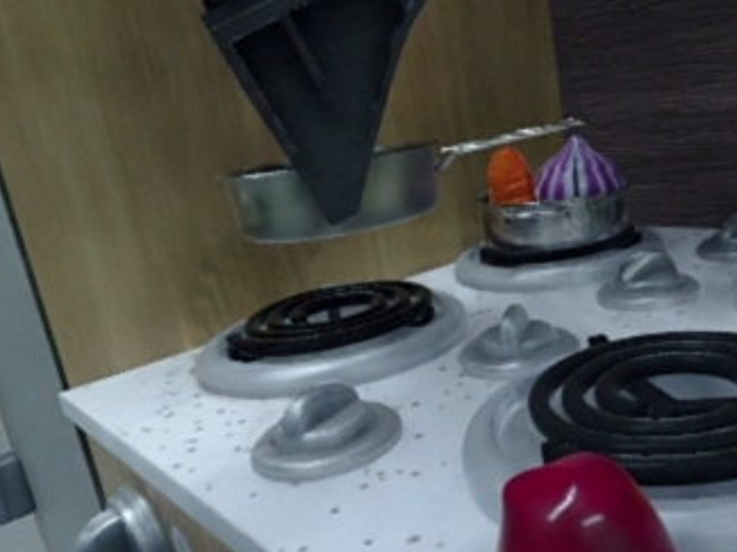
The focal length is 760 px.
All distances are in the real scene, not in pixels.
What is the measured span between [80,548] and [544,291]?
24.8 cm

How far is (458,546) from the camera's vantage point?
19.6 cm

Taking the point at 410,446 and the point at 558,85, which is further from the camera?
the point at 558,85

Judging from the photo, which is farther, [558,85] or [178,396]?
[558,85]

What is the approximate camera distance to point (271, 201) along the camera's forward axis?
12.16 inches

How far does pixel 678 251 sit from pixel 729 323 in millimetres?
144

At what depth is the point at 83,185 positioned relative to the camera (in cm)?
40.0

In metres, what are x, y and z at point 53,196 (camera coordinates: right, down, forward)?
(-0.145, -0.037, 0.394)

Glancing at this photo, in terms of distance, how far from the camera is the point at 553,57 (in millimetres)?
557

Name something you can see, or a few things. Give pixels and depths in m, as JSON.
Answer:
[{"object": "stove knob", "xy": [333, 412], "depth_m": 0.272}, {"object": "silver pan", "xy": [280, 198], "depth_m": 0.307}]

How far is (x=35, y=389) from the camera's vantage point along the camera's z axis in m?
0.492

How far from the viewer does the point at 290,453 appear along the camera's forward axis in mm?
260

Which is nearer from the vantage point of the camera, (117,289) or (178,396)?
(178,396)

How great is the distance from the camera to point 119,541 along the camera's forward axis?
0.338 metres

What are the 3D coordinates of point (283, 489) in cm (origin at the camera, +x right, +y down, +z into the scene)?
(-2.6, 6.8, 25.0)

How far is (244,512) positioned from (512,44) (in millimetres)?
403

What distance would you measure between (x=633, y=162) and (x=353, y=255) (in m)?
0.213

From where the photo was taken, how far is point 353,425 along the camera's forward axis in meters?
0.261
